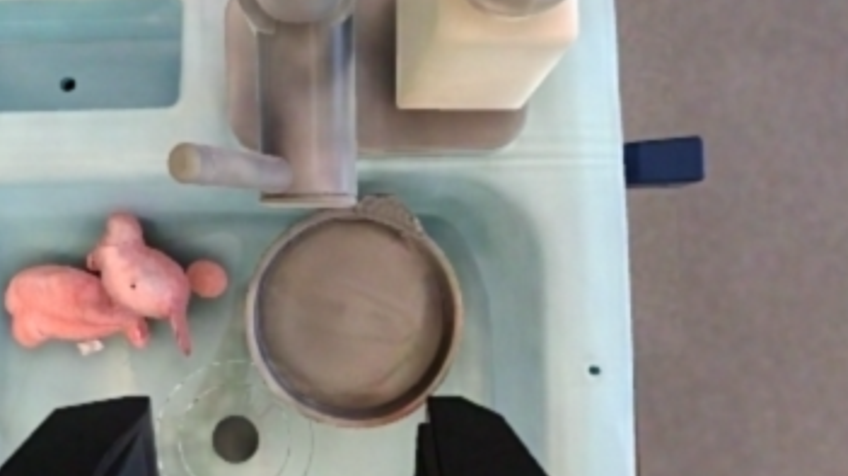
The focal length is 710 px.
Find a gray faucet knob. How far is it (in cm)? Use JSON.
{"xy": [245, 172], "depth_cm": 15.0}
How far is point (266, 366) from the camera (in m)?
0.216
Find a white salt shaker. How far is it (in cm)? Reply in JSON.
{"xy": [472, 10], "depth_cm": 14.7}
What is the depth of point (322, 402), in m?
0.223
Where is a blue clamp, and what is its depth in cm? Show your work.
Location: (689, 167)
Endpoints: (661, 140), (665, 188)
Size in the image = √((665 - 661)² + (188 - 140)²) = 48 px
Physical size ≈ 1.7 cm
Depth = focal length × physical size / size in the image = 710 × 1.7 / 48 = 25.1 cm
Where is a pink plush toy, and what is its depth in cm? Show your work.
Location: (64, 310)
Endpoints: (12, 281), (226, 286)
Size in the image = √((226 - 12)² + (286 - 281)²) = 214 px
Physical size ≈ 7.7 cm
Depth = focal length × physical size / size in the image = 710 × 7.7 / 214 = 25.5 cm
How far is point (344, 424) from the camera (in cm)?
21.4
